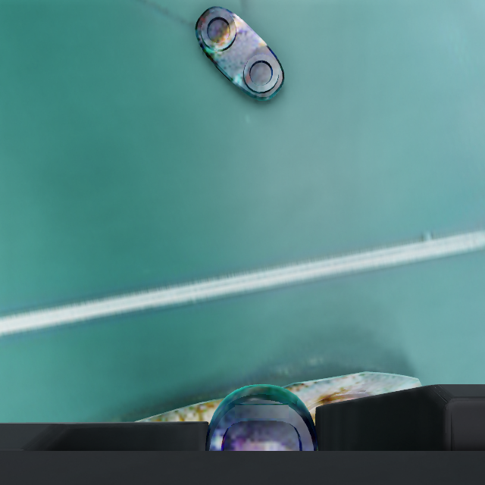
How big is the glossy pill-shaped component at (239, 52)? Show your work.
Real span ≈ 3.5 cm
Endpoints: (201, 15), (278, 91)
Span in pixels = √((278 - 201)² + (91 - 15)²) = 108 px
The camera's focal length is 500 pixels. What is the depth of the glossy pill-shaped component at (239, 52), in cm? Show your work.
Depth = focal length × real span / span in pixels = 500 × 3.5 / 108 = 16.2 cm
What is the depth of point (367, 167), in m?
0.172
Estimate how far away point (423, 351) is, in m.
0.180
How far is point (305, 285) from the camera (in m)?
0.177
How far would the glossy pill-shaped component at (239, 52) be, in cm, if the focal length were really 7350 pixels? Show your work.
Depth = focal length × real span / span in pixels = 7350 × 3.5 / 108 = 238.2 cm
